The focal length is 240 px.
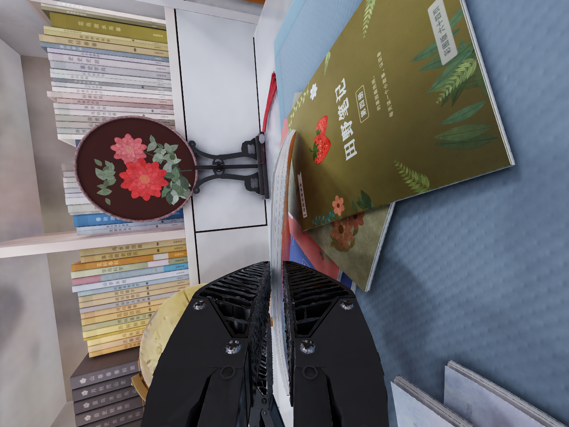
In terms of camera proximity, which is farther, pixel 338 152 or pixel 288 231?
pixel 288 231

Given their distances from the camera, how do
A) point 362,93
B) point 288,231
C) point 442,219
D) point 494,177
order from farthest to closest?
point 288,231 → point 362,93 → point 442,219 → point 494,177

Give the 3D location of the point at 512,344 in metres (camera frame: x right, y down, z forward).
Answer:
(0.120, 0.069, 0.124)

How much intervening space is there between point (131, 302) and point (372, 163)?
600 mm

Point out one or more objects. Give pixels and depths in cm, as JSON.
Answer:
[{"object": "shelf book", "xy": [112, 350], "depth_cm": 53.1}, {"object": "round floral fan", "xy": [144, 166], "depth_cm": 47.4}, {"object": "black fan stand", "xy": [262, 168], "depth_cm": 54.2}, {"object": "olive green book", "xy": [410, 125], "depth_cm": 15.4}]

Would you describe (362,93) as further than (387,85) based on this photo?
Yes

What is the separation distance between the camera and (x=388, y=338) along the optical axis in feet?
0.685

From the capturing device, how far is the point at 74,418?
0.633m

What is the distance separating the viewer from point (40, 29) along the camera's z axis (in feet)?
1.767

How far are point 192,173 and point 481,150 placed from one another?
491mm

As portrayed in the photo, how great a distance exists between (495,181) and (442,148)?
0.101 ft

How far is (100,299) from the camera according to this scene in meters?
0.519

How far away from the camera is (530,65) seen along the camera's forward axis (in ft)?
0.355

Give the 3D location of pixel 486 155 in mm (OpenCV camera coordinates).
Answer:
(101, -29, 118)

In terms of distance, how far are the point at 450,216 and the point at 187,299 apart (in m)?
0.399

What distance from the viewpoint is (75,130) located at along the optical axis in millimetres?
487

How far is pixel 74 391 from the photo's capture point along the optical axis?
0.469 m

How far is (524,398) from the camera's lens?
0.396 feet
